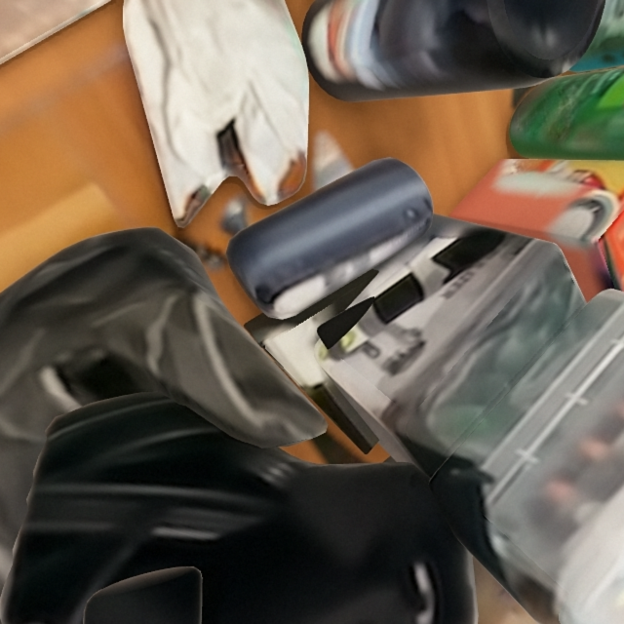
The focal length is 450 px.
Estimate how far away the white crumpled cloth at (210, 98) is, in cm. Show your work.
True span ≈ 7.1 cm
Edge pixels: (146, 116), (308, 73)
Apparent span = sqrt((308 - 146)^2 + (116 - 73)^2) = 168 px
Depth = focal length * true span / apparent span = 450 * 7.1 / 168 = 19.0 cm
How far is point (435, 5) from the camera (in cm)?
13.5
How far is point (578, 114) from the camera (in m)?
0.246
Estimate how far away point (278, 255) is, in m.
0.190
